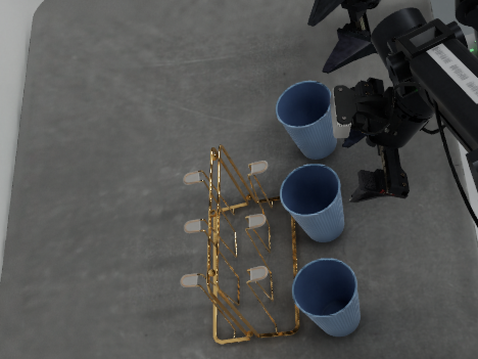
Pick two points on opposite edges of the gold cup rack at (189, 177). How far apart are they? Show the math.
Real span ≈ 27.8 cm
Edges: (213, 147), (247, 340)
Span in pixels = √((247 − 213)² + (340 − 147)²) = 196 px
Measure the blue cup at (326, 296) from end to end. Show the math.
Real span ≈ 8.1 cm
Edges: (294, 300), (358, 294)
Span in pixels = √((358 − 294)² + (300 − 294)²) = 64 px
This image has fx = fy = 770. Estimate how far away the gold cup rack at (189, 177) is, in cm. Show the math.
Depth = focal length × real span / span in pixels = 770 × 27.8 / 196 = 109.2 cm
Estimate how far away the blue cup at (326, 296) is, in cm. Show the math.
Depth = focal length × real span / span in pixels = 770 × 8.1 / 64 = 97.5 cm
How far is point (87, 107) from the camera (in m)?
1.454
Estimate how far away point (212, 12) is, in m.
1.432
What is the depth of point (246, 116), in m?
1.296
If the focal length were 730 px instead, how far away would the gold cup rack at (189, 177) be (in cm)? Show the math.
Depth = focal length × real span / span in pixels = 730 × 27.8 / 196 = 103.5 cm
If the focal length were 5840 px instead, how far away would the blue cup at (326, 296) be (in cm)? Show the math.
Depth = focal length × real span / span in pixels = 5840 × 8.1 / 64 = 739.1 cm
